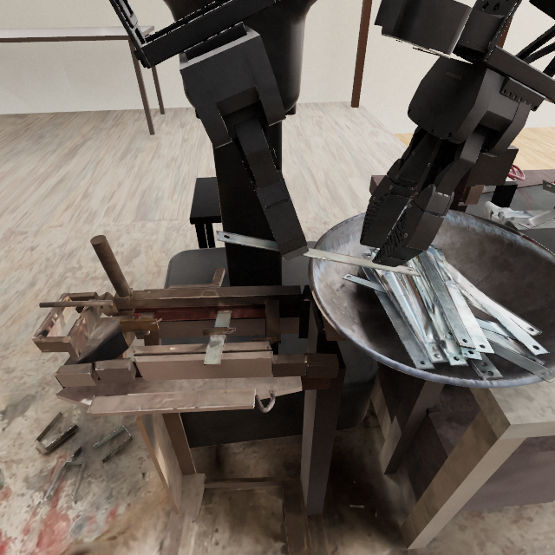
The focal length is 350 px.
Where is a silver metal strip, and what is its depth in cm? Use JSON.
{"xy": [451, 308], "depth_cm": 43.1}
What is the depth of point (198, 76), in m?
0.220
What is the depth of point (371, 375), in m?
0.860
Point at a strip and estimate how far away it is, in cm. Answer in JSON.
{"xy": [506, 319], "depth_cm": 42.9}
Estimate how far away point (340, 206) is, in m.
2.152
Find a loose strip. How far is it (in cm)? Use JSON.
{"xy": [453, 349], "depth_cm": 38.6}
